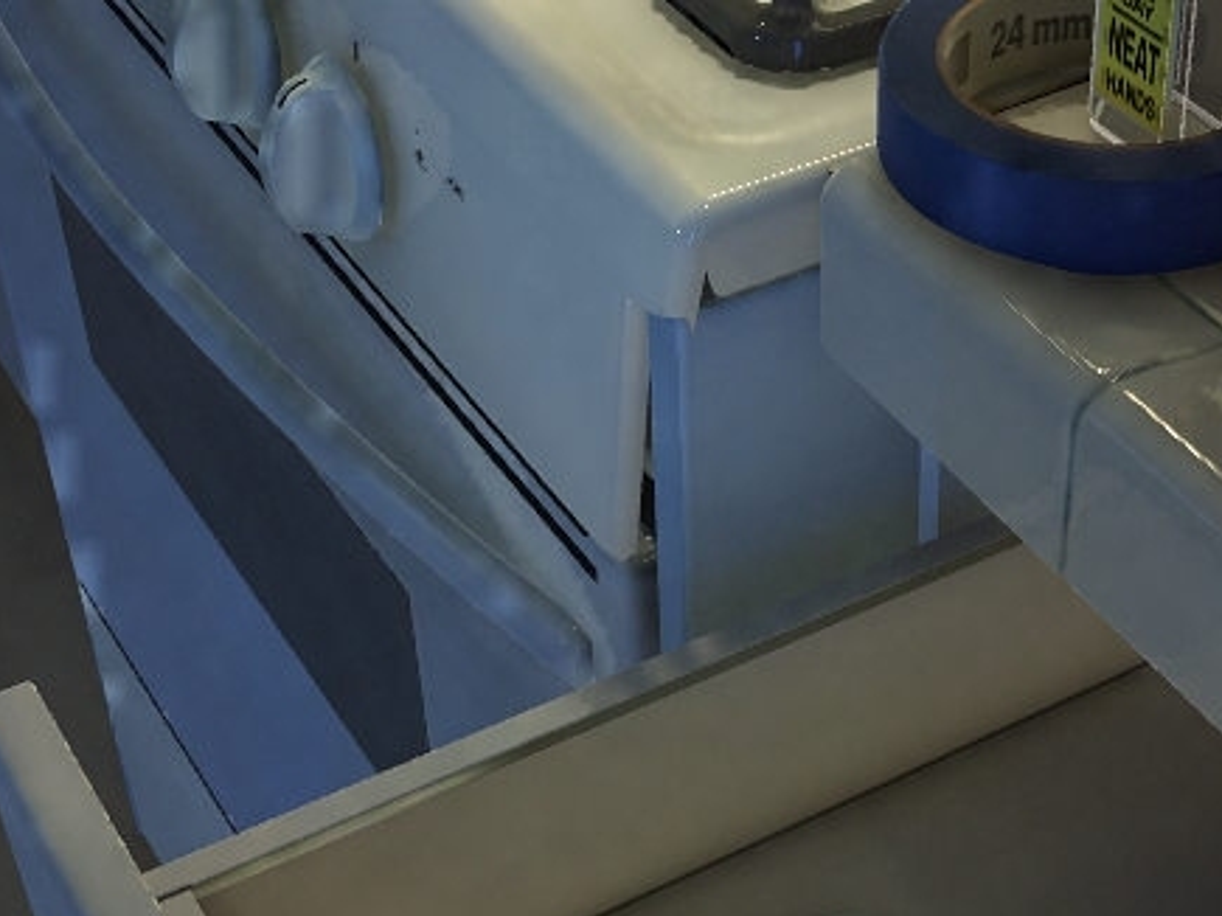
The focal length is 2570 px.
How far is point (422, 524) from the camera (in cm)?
79.2
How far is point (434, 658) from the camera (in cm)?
90.6
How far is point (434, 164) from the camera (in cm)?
71.8
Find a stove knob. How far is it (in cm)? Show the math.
Position in the image: (335, 136)
Opposite edges: (321, 54), (321, 233)
Size in the image = 233 − 54 = 179 px
Physical size ≈ 5.3 cm
Distance = focal length × physical size / size in the image = 2570 × 5.3 / 179 = 76.1 cm
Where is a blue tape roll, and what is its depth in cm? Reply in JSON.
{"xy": [1007, 203], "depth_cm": 57.9}
